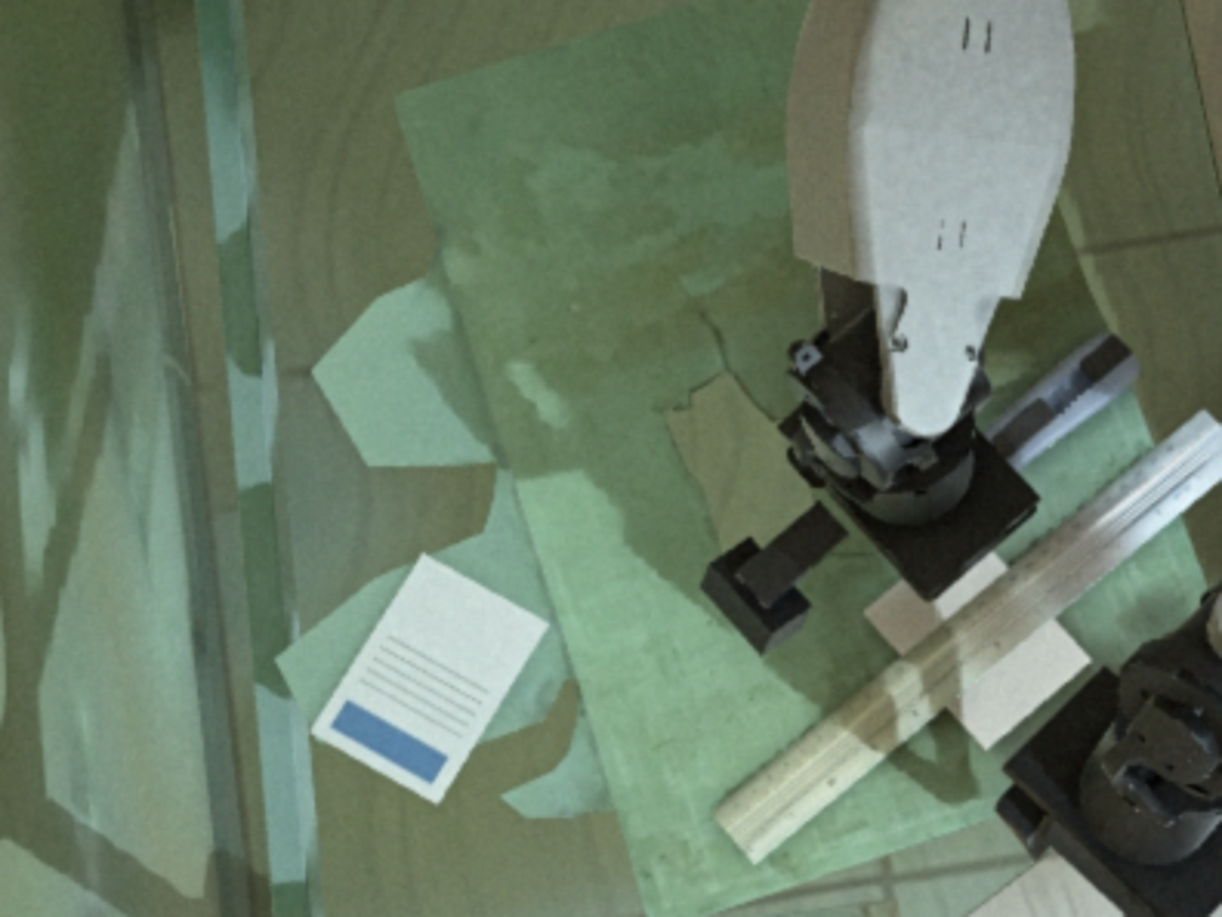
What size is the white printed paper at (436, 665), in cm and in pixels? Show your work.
True span ≈ 9.9 cm
Edges: (373, 768), (484, 589)
Apparent span = sqrt((484 - 373)^2 + (768 - 589)^2) = 211 px
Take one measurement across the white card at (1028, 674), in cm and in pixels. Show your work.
True span ≈ 6.6 cm
Edges: (965, 728), (1071, 639)
Apparent span = sqrt((1071 - 965)^2 + (728 - 639)^2) = 138 px
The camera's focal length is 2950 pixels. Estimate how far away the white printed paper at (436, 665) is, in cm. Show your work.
Depth = focal length * true span / apparent span = 2950 * 9.9 / 211 = 138.4 cm
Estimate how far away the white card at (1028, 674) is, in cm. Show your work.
Depth = focal length * true span / apparent span = 2950 * 6.6 / 138 = 141.1 cm
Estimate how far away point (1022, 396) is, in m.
1.412
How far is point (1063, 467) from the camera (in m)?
1.411
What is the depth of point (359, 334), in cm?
143.0
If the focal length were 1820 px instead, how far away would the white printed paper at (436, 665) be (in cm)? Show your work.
Depth = focal length * true span / apparent span = 1820 * 9.9 / 211 = 85.4 cm
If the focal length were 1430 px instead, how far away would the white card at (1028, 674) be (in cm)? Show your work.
Depth = focal length * true span / apparent span = 1430 * 6.6 / 138 = 68.4 cm
